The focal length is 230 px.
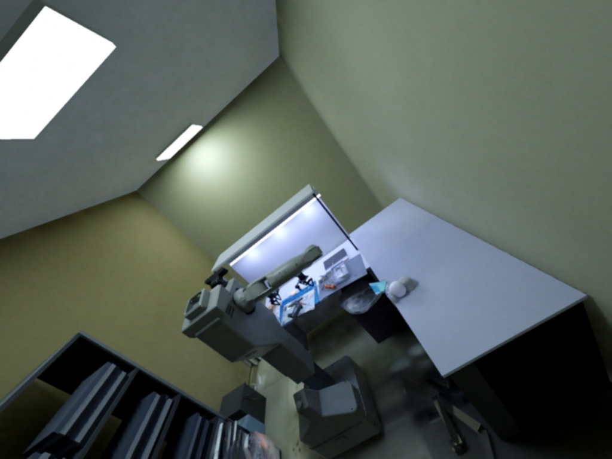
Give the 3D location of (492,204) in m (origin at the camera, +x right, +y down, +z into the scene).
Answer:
(0.848, -0.113, 1.053)

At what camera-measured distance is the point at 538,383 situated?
1.10m

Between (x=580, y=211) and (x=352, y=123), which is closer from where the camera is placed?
(x=580, y=211)

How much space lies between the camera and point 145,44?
1.19 metres

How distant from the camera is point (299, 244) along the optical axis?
7.909ft

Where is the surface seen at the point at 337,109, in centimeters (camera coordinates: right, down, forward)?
(30.6, -114.8, 222.2)

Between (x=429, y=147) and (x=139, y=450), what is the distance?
2.25 m

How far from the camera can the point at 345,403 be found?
5.062 ft

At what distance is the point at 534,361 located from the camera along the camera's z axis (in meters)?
1.03

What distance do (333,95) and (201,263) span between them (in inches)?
115.55

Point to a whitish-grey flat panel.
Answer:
[307,296]

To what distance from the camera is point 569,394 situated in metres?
1.15

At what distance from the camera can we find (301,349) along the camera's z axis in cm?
169.4

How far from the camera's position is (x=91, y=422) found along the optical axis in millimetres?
1202

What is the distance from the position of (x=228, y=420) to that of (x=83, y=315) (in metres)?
1.44

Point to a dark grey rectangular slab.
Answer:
[337, 258]

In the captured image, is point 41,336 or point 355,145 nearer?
point 41,336

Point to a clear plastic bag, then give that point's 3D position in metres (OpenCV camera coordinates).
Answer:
[355, 303], at (0.427, 0.631, 1.983)

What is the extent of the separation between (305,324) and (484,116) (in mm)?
2615

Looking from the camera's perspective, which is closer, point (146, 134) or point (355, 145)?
point (146, 134)
